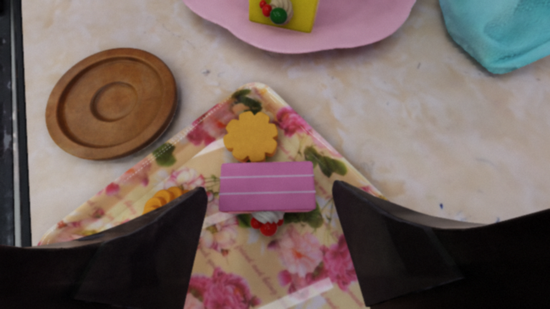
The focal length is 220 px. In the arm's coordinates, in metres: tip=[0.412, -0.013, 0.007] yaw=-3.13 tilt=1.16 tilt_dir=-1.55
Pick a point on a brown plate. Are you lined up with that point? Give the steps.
Brown plate: pixel (110, 94)
Going straight down, the gripper lands at: (268, 182)
Offset right in the picture ≈ -0.141 m
Offset up in the picture ≈ 0.092 m
Picture right, in the arm's axes = (cos(yaw), sin(yaw)) = (cos(-3.13), sin(-3.13)) = (-1.000, -0.012)
Picture up, in the arm's axes = (-sin(yaw), cos(yaw)) = (0.012, -1.000)
Move = offset right × picture right + offset up × picture up = -0.141 × (-1.000, -0.012) + 0.092 × (0.012, -1.000) = (0.142, -0.090) m
New position = tip + move = (0.412, -0.013) + (0.142, -0.090) = (0.554, -0.103) m
Distance to move = √(0.142² + (-0.090)²) = 0.168 m
Lined up (within 0.02 m)? 0.168 ≥ 0.02, so no
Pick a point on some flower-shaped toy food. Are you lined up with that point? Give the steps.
Flower-shaped toy food: pixel (253, 136)
Going straight down, the gripper lands at: (268, 182)
Offset right in the picture ≈ -0.012 m
Offset up in the picture ≈ 0.042 m
Picture right, in the arm's axes = (cos(yaw), sin(yaw)) = (cos(-3.13), sin(-3.13)) = (-1.000, -0.012)
Picture up, in the arm's axes = (-sin(yaw), cos(yaw)) = (0.012, -1.000)
Move = offset right × picture right + offset up × picture up = -0.012 × (-1.000, -0.012) + 0.042 × (0.012, -1.000) = (0.013, -0.042) m
New position = tip + move = (0.412, -0.013) + (0.013, -0.042) = (0.425, -0.055) m
Distance to move = √(0.013² + (-0.042)²) = 0.044 m
Lined up (within 0.02 m)? 0.044 ≥ 0.02, so no
